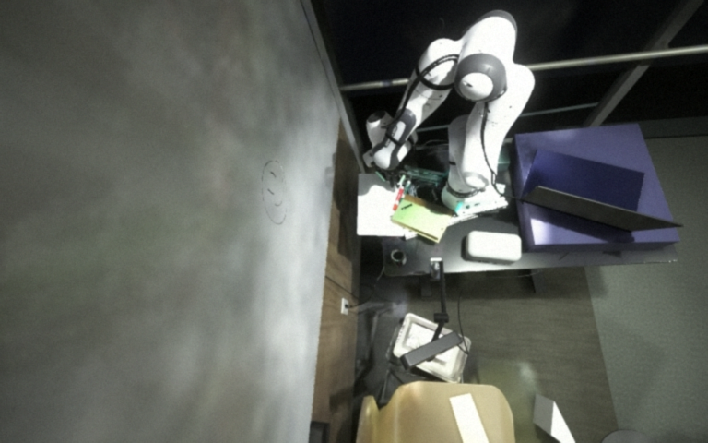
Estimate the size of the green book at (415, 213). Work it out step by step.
Real size ≈ 21.9 cm
Edges: (398, 206), (446, 226)
Size in the image = √((446 - 398)² + (226 - 206)²) = 52 px
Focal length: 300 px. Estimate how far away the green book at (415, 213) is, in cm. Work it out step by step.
Depth = focal length · real size / size in the image = 300 · 21.9 / 52 = 126.3 cm
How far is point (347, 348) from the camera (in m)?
1.835
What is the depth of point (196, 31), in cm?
60.4
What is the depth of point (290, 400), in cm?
102.0
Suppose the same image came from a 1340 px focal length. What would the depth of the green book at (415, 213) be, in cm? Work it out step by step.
Depth = focal length · real size / size in the image = 1340 · 21.9 / 52 = 564.3 cm
